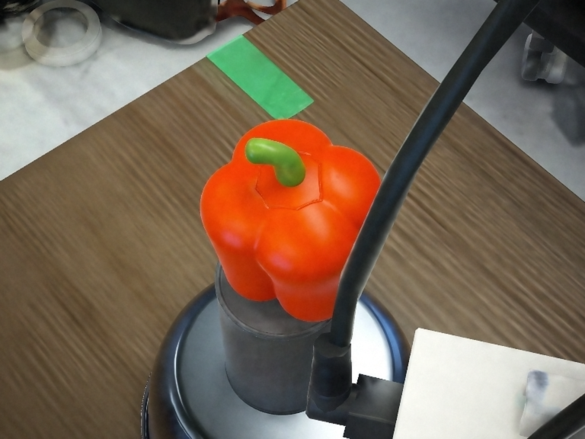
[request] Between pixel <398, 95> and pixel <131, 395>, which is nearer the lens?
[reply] pixel <131, 395>
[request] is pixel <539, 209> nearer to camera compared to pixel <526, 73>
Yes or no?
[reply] yes
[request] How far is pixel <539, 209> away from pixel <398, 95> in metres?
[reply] about 0.093 metres
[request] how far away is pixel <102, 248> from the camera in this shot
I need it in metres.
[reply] about 0.455 metres
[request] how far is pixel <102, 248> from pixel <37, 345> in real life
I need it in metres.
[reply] about 0.054 metres
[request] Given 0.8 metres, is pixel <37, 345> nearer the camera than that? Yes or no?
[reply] yes
